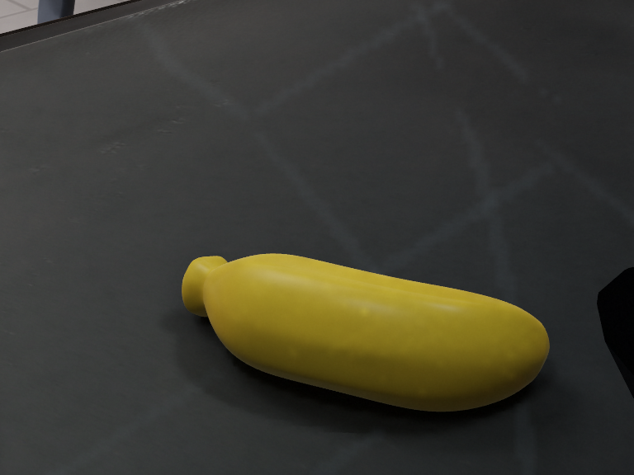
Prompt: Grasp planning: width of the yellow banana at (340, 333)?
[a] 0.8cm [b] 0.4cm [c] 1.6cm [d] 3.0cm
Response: d

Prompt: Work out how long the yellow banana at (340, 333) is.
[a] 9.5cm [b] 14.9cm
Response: a

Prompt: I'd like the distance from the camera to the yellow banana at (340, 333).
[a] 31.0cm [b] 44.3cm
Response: a

